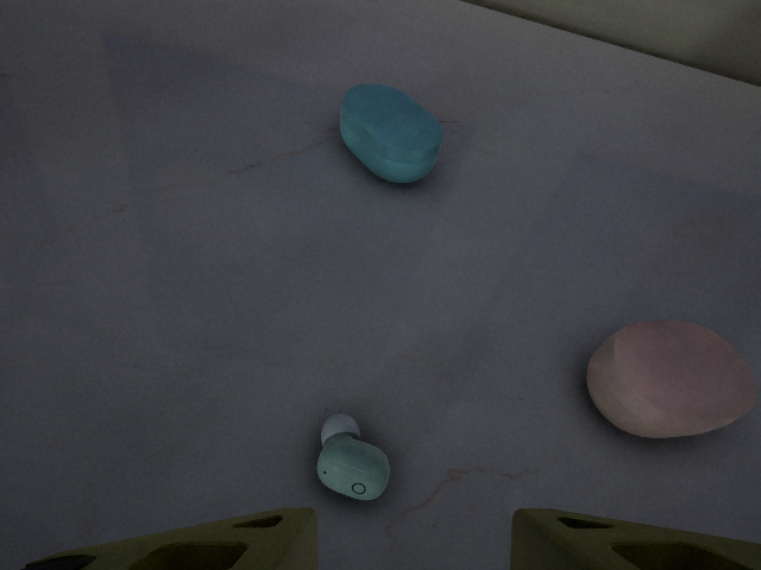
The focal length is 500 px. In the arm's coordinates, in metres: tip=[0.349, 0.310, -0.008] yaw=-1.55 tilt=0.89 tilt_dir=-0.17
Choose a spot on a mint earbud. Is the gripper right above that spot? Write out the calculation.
Mint earbud: pixel (360, 462)
Spot straight below the gripper: below the image
Gap right in the image: about 0.001 m
Gap up in the image: about 0.032 m
Image right, in the arm's axes = (cos(yaw), sin(yaw)) = (cos(-1.55), sin(-1.55)) = (0.021, -1.000)
Image up, in the arm's axes = (-sin(yaw), cos(yaw)) = (1.000, 0.021)
Move = gap right * image right + gap up * image up = 0.001 * (0.021, -1.000) + 0.032 * (1.000, 0.021) = (0.032, 0.000) m
Target = tip + move = (0.349, 0.310) + (0.032, 0.000) = (0.381, 0.310) m
Length of the move = sqrt(0.032^2 + 0.000^2) = 0.032 m
Lined up (within 0.02 m)? 0.032 >= 0.02, so no
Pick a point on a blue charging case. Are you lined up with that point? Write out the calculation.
Blue charging case: pixel (387, 113)
Spot straight below the gripper: below the image
Gap right in the image: about 0.007 m
Gap up in the image: about 0.203 m
Image right, in the arm's axes = (cos(yaw), sin(yaw)) = (cos(-1.55), sin(-1.55)) = (0.021, -1.000)
Image up, in the arm's axes = (-sin(yaw), cos(yaw)) = (1.000, 0.021)
Move = gap right * image right + gap up * image up = 0.007 * (0.021, -1.000) + 0.203 * (1.000, 0.021) = (0.203, -0.003) m
Target = tip + move = (0.349, 0.310) + (0.203, -0.003) = (0.552, 0.307) m
Length of the move = sqrt(0.203^2 + (-0.003)^2) = 0.203 m
Lined up (within 0.02 m)? 0.203 >= 0.02, so no
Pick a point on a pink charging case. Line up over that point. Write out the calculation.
Pink charging case: pixel (698, 371)
Spot straight below the gripper: below the image
Gap right in the image: about 0.120 m
Gap up in the image: about 0.071 m
Image right, in the arm's axes = (cos(yaw), sin(yaw)) = (cos(-1.55), sin(-1.55)) = (0.021, -1.000)
Image up, in the arm's axes = (-sin(yaw), cos(yaw)) = (1.000, 0.021)
Move = gap right * image right + gap up * image up = 0.120 * (0.021, -1.000) + 0.071 * (1.000, 0.021) = (0.074, -0.119) m
Target = tip + move = (0.349, 0.310) + (0.074, -0.119) = (0.423, 0.191) m
Length of the move = sqrt(0.074^2 + (-0.119)^2) = 0.140 m
Lined up before moving (within 0.02 m)? 0.140 >= 0.02, so no
